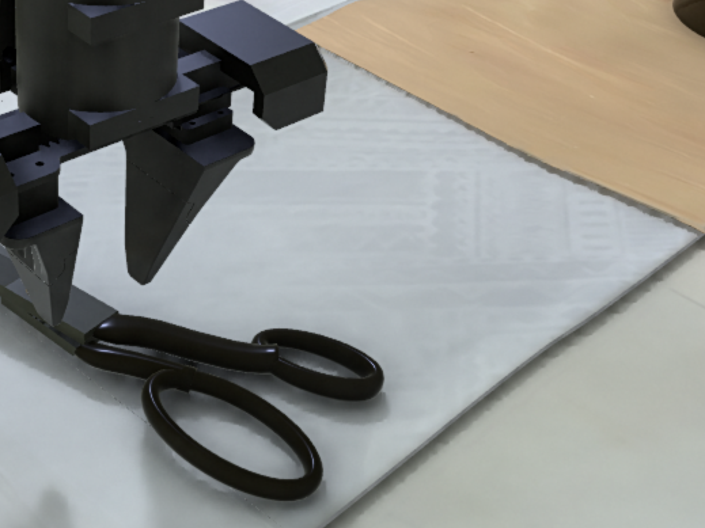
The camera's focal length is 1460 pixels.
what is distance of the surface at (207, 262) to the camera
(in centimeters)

68.8

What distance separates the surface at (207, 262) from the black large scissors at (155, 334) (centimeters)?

7.4

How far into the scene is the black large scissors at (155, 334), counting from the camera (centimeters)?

62.2

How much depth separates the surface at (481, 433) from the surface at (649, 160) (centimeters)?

18.3

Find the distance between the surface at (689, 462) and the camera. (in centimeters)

63.0

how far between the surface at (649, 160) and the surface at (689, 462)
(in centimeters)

23.0

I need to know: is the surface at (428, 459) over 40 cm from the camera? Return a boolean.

True

